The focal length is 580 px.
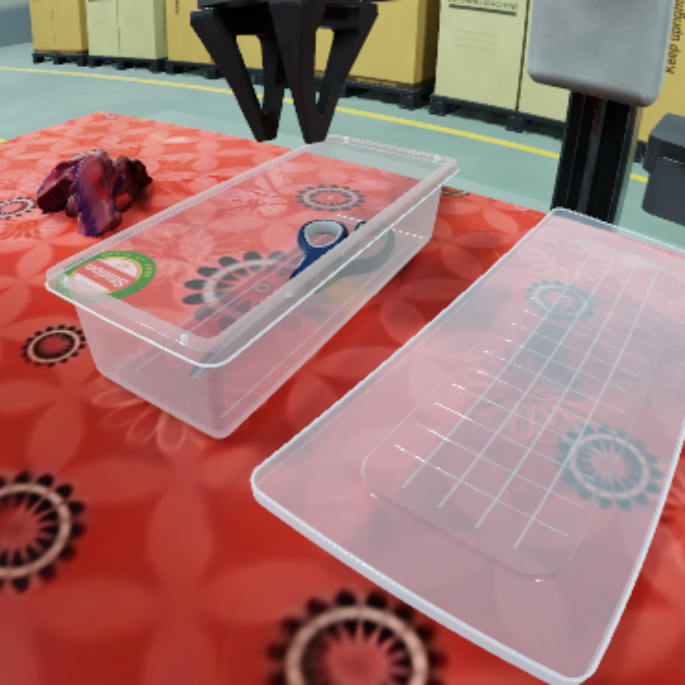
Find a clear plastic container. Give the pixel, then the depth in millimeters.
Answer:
(176, 318), 338 millimeters

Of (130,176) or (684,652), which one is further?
(130,176)

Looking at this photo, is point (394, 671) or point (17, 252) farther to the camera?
point (17, 252)

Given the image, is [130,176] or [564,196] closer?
[130,176]

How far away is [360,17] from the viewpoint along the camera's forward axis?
25.4cm

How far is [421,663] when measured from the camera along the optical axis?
0.182 m

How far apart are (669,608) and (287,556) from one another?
0.513 ft

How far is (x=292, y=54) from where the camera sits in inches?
9.43

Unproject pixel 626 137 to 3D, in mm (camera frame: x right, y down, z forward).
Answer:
(399, -272, 697)

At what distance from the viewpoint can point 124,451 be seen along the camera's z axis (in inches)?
10.05

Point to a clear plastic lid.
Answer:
(551, 440)

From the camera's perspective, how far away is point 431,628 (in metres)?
0.193

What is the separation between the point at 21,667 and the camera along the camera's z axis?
0.534ft

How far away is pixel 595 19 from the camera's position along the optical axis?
53.6 centimetres

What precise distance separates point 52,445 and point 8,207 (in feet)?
1.109

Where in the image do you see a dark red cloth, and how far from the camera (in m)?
[93,200], 0.422 m

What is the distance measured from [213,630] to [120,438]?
0.111 meters

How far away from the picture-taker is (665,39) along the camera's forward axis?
20.18 inches

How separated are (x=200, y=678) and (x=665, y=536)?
0.649ft

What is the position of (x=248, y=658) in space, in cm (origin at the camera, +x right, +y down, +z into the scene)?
(-3.1, 11.2, 18.1)
